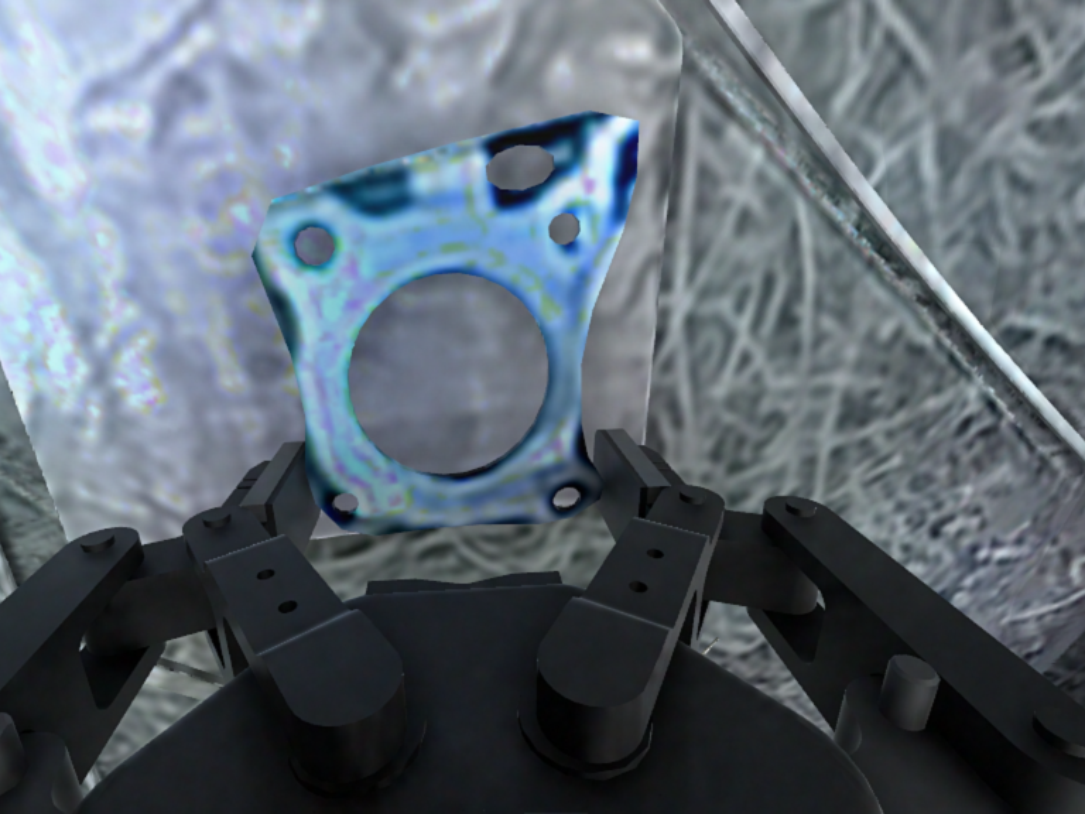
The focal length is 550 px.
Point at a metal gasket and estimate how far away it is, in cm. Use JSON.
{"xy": [369, 218], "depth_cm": 11.9}
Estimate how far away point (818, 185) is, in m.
0.176
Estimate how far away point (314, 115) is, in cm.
13.8
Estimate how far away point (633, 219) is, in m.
0.151
